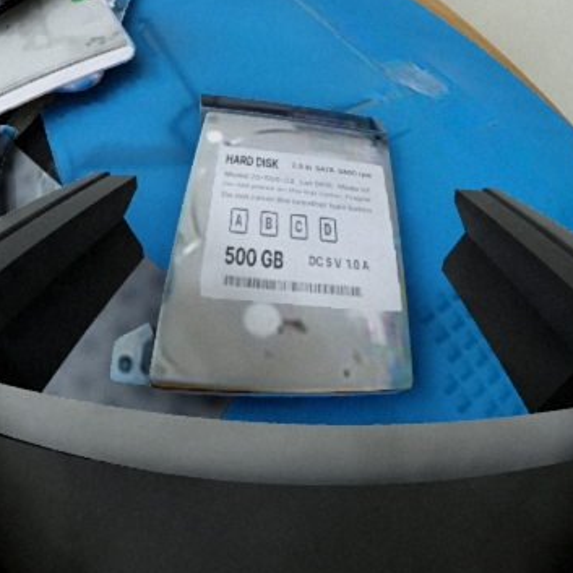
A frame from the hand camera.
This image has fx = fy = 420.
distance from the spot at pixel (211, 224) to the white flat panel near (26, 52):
0.121 metres
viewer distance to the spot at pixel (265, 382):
0.111 metres
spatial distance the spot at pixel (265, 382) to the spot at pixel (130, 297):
0.050 metres
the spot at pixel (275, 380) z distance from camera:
0.112 metres
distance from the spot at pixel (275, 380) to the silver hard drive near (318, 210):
0.056 metres
